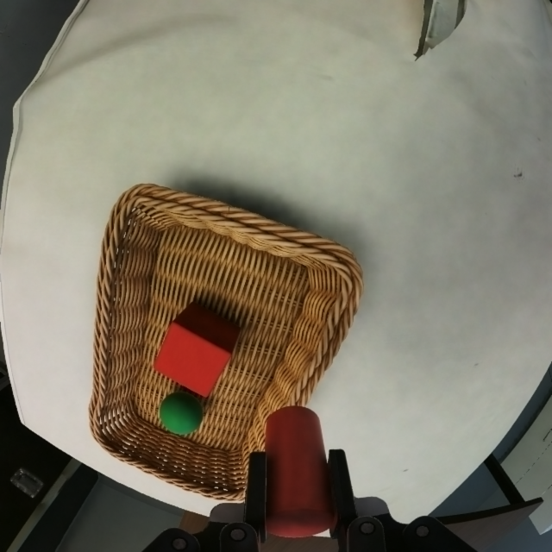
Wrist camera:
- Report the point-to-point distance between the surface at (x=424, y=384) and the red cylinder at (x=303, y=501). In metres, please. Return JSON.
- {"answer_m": 0.256}
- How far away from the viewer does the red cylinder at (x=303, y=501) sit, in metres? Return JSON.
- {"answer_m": 0.077}
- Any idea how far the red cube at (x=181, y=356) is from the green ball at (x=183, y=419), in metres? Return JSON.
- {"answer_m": 0.076}
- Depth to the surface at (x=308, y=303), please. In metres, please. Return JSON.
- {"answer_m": 0.237}
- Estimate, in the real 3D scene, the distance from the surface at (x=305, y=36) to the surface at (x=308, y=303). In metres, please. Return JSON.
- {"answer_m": 0.249}
